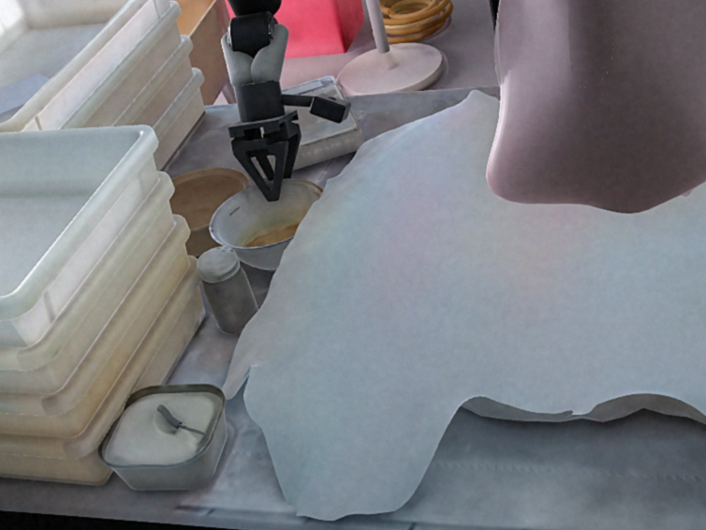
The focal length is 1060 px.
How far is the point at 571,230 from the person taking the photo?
104.9cm

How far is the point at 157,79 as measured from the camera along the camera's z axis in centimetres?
152.0

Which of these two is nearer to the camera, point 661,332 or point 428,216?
point 661,332

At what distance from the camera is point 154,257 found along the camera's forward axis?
1.13 m

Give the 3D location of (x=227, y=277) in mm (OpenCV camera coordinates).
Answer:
(-140, 14, 1174)

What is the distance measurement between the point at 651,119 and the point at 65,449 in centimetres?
65.1

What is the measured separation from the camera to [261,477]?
3.378 ft

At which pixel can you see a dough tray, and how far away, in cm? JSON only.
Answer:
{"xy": [111, 283], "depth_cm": 106.4}

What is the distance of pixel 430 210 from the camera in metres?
1.12

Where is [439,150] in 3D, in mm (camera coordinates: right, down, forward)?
(96, -127, 1175)

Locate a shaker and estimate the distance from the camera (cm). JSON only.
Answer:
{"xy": [231, 316], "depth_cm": 120.0}

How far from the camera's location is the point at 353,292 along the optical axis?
1086 mm

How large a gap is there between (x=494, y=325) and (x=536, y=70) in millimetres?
401

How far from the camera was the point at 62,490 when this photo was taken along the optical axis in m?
1.08

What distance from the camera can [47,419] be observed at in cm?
101.4

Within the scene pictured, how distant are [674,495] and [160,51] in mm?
995

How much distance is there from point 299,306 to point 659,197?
53.6cm

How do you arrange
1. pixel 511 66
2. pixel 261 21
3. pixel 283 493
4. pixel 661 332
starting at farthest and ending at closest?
pixel 261 21
pixel 283 493
pixel 661 332
pixel 511 66

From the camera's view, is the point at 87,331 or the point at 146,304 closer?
the point at 87,331
